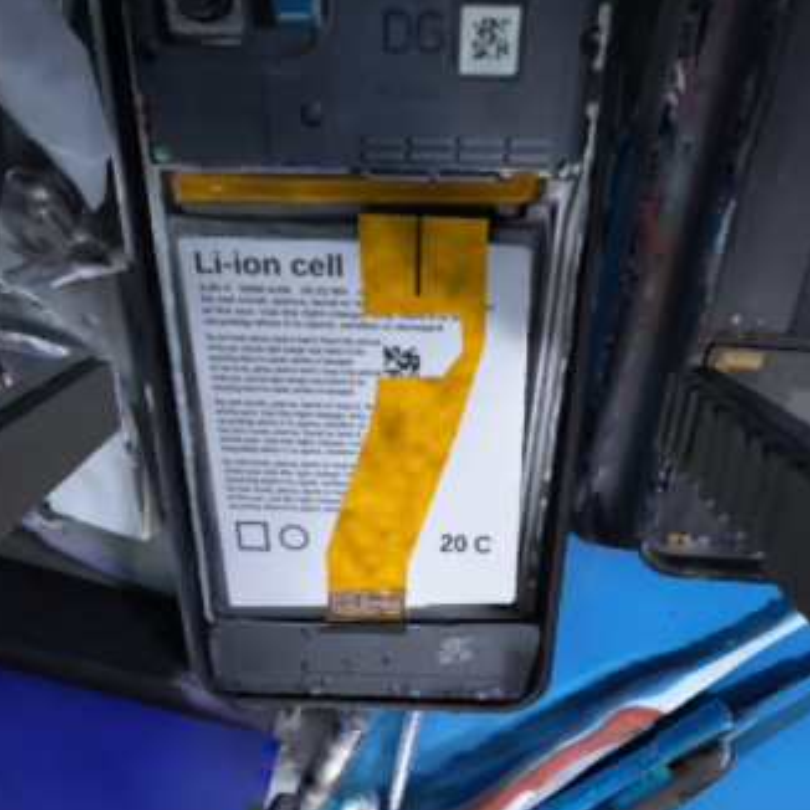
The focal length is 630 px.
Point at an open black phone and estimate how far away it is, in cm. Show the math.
Position in the image: (294, 93)
Endpoints: (151, 224), (586, 224)
Size in the image = 586 - 151 = 435 px
True size: about 7.4 cm
Depth = focal length * true size / size in the image = 630 * 7.4 / 435 = 10.7 cm
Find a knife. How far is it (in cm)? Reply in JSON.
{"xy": [764, 721], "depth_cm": 17.4}
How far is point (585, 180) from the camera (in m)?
0.104
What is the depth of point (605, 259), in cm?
12.4
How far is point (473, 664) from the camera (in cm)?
14.5
